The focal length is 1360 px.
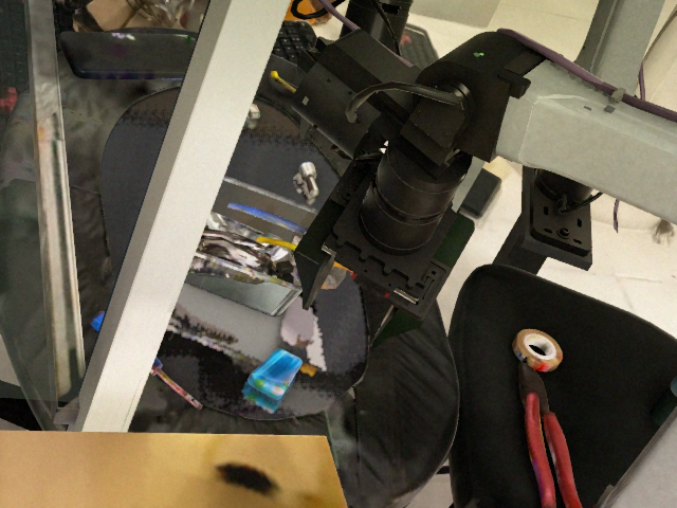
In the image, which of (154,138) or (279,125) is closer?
(154,138)

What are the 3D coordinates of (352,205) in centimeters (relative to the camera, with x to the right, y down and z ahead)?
(1.1, -3.6, 100.8)

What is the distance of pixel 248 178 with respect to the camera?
134.5cm

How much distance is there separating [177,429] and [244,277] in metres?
0.161

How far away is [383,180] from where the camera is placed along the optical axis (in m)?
0.938

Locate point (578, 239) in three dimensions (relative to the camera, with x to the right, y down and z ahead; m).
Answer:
(0.261, -0.016, 1.477)

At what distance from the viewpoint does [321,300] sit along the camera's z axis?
49.26 inches

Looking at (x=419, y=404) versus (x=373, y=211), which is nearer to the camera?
(x=373, y=211)

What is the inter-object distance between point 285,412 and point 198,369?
0.265 ft

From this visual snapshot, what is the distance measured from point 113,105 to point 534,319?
0.482 meters

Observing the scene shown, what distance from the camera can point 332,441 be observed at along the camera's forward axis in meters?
1.124

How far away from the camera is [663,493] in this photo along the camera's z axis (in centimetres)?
91.6

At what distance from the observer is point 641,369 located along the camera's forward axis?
1.406 meters

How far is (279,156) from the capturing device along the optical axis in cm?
138.9

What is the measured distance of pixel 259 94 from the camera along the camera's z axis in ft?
4.759

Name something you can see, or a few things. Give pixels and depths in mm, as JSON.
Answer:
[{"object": "silver plug", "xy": [310, 173], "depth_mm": 1365}, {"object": "shiny blue block", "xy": [273, 368], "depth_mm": 1147}, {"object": "beige tape roll", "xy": [522, 340], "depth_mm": 1350}, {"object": "black phone", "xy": [177, 52], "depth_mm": 1439}]

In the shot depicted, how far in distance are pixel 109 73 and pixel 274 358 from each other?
15.37 inches

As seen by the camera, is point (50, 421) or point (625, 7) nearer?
point (50, 421)
